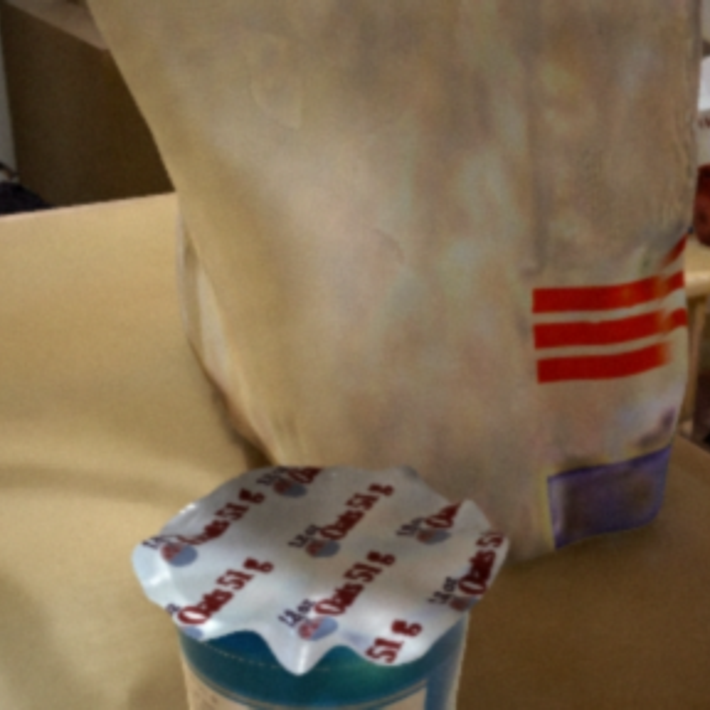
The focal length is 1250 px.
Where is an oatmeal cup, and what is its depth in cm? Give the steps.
Location: (356, 612)
Edges: (143, 586), (489, 586)
Size in pixels = 489 - 143 = 346 px
Real size ≈ 9.2 cm
Depth = focal length * real size / size in pixels = 1250 * 9.2 / 346 = 33.2 cm
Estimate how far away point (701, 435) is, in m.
2.018
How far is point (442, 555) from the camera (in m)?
0.343
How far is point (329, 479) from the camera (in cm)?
38.1
